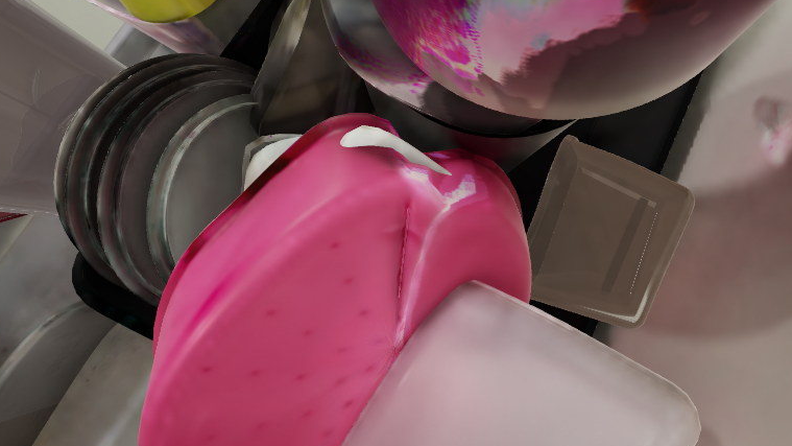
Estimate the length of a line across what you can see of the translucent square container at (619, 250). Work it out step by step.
Real span ≈ 10.5 cm
Edges: (569, 311), (633, 162)
Apparent span = sqrt((633 - 569)^2 + (311 - 162)^2) = 162 px
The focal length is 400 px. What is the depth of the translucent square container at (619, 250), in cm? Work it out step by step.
Depth = focal length * real span / apparent span = 400 * 10.5 / 162 = 25.9 cm
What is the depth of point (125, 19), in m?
0.292
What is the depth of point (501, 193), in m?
0.224
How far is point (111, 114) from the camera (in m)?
0.231
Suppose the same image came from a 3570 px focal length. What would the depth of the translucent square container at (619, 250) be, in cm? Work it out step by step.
Depth = focal length * real span / apparent span = 3570 * 10.5 / 162 = 231.4 cm
